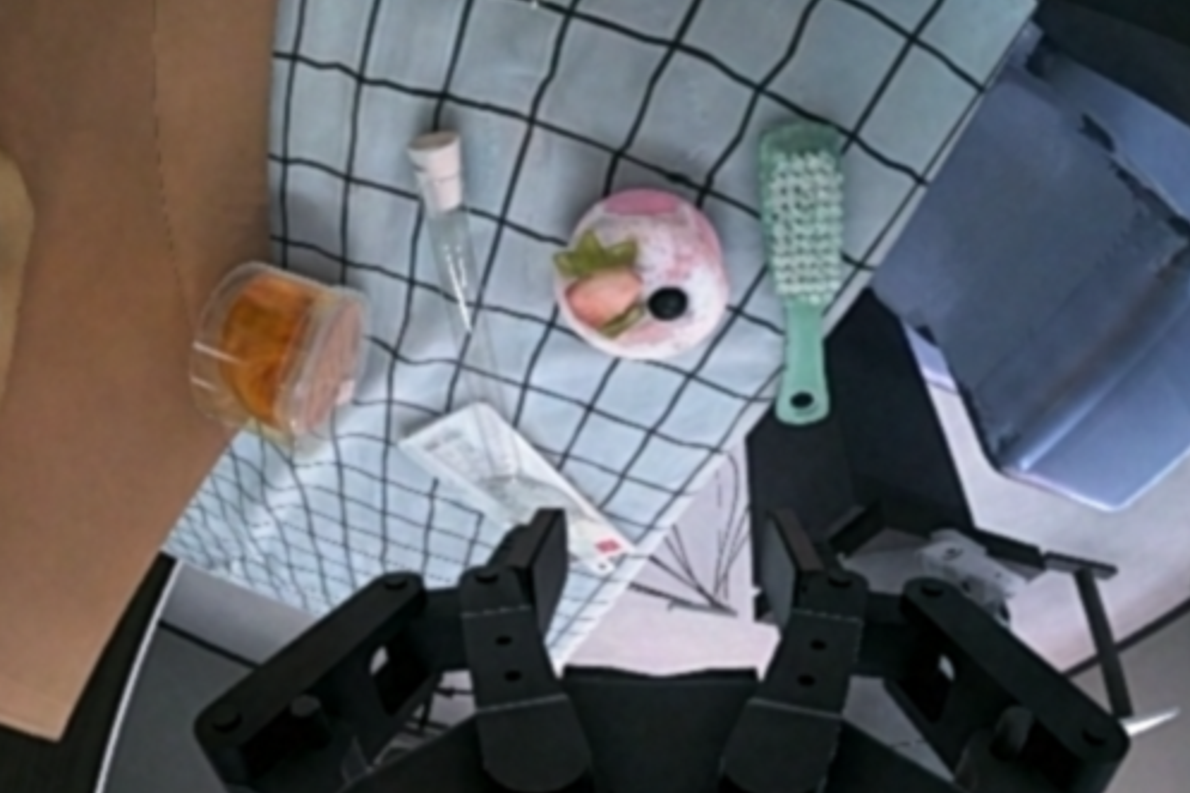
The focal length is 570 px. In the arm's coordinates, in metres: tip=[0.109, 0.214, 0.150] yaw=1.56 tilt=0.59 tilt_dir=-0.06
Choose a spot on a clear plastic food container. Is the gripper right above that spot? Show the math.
Clear plastic food container: at (255, 295)
Where the gripper would land: (676, 324)
Offset right in the picture ≈ -0.186 m
Offset up in the picture ≈ 0.022 m
Picture right, in the arm's axes = (cos(yaw), sin(yaw)) = (cos(1.56), sin(1.56)) = (0.011, 1.000)
Picture up, in the arm's axes = (-sin(yaw), cos(yaw)) = (-1.000, 0.011)
Move = offset right · picture right + offset up · picture up = -0.186 · (0.011, 1.000) + 0.022 · (-1.000, 0.011) = (-0.024, -0.186) m
New position = tip + move = (0.109, 0.214) + (-0.024, -0.186) = (0.085, 0.028) m
Length of the move = √((-0.024)² + (-0.186)²) = 0.188 m
Lined up (within 0.02 m)? 0.188 ≥ 0.02, so no
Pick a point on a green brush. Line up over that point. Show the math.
Green brush: at (793, 180)
Where the gripper would land: (676, 324)
Offset right in the picture ≈ 0.041 m
Offset up in the picture ≈ 0.052 m
Picture right, in the arm's axes = (cos(yaw), sin(yaw)) = (cos(1.56), sin(1.56)) = (0.011, 1.000)
Picture up, in the arm's axes = (-sin(yaw), cos(yaw)) = (-1.000, 0.011)
Move = offset right · picture right + offset up · picture up = 0.041 · (0.011, 1.000) + 0.052 · (-1.000, 0.011) = (-0.052, 0.042) m
New position = tip + move = (0.109, 0.214) + (-0.052, 0.042) = (0.057, 0.256) m
Length of the move = √((-0.052)² + 0.042²) = 0.067 m
Lined up before moving (within 0.02 m)? 0.067 ≥ 0.02, so no
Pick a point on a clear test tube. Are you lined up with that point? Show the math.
Clear test tube: at (451, 212)
Where the gripper would land: (676, 324)
Offset right in the picture ≈ -0.090 m
Offset up in the picture ≈ 0.039 m
Picture right, in the arm's axes = (cos(yaw), sin(yaw)) = (cos(1.56), sin(1.56)) = (0.011, 1.000)
Picture up, in the arm's axes = (-sin(yaw), cos(yaw)) = (-1.000, 0.011)
Move = offset right · picture right + offset up · picture up = -0.090 · (0.011, 1.000) + 0.039 · (-1.000, 0.011) = (-0.040, -0.090) m
New position = tip + move = (0.109, 0.214) + (-0.040, -0.090) = (0.069, 0.124) m
Length of the move = √((-0.040)² + (-0.090)²) = 0.098 m
Lined up (within 0.02 m)? 0.098 ≥ 0.02, so no
